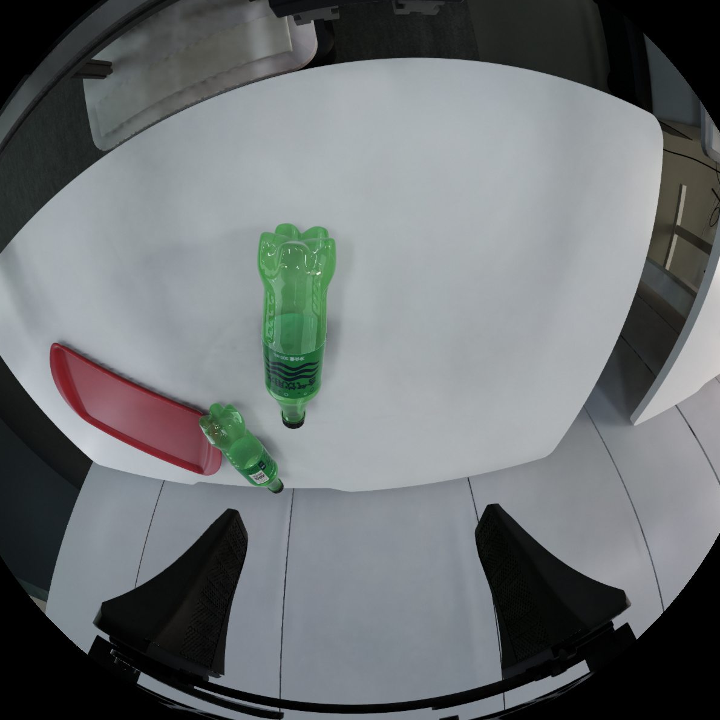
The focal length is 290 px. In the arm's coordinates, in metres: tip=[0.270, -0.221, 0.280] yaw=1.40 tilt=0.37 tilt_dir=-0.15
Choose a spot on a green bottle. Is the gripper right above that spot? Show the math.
Green bottle: at (290, 353)
Where the gripper would land: (356, 280)
Offset right in the image ≈ -0.058 m
Offset up in the image ≈ -0.036 m
Image right, in the arm's axes = (cos(yaw), sin(yaw)) = (cos(1.40), sin(1.40)) = (0.170, 0.985)
Image up, in the arm's axes = (-sin(yaw), cos(yaw)) = (-0.985, 0.170)
Move = offset right · image right + offset up · image up = -0.058 · (0.170, 0.985) + (-0.036) · (-0.985, 0.170) = (0.026, -0.063) m
Target = tip + move = (0.270, -0.221) + (0.026, -0.063) = (0.296, -0.284) m
Distance to move = √(0.026² + (-0.063)²) = 0.068 m
Lined up (within 0.02 m)? 0.068 ≥ 0.02, so no
